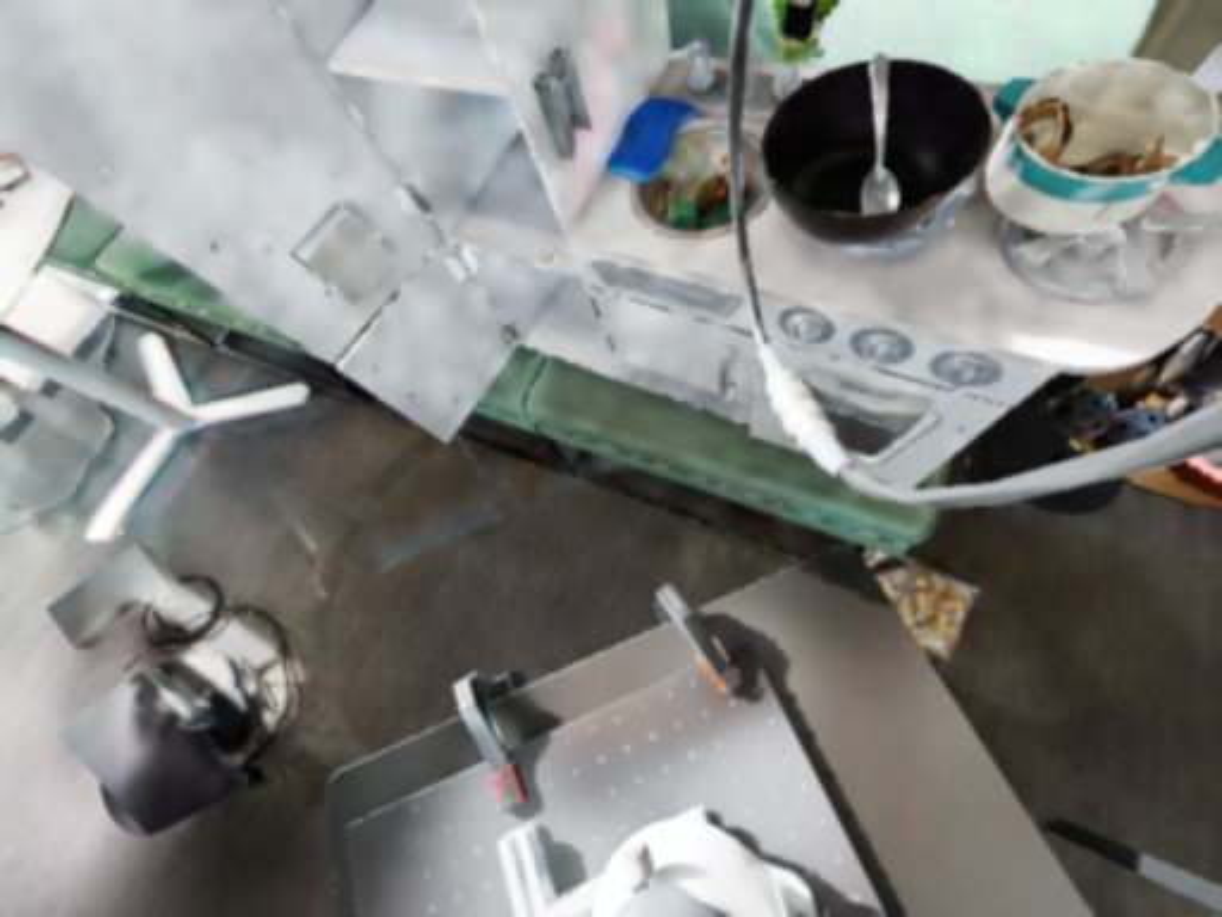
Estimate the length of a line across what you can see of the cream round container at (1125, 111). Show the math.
Physical span ~ 13.3 cm
Edge pixels: (1103, 60), (1103, 228)
Apparent span = 228 - 60 = 168 px
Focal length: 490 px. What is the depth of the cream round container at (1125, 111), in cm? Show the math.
Distance = focal length * physical span / apparent span = 490 * 13.3 / 168 = 38.8 cm
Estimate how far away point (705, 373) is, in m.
0.709
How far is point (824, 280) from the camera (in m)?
0.467
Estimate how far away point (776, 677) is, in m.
0.450
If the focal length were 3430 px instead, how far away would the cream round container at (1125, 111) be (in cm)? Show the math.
Distance = focal length * physical span / apparent span = 3430 * 13.3 / 168 = 271.5 cm
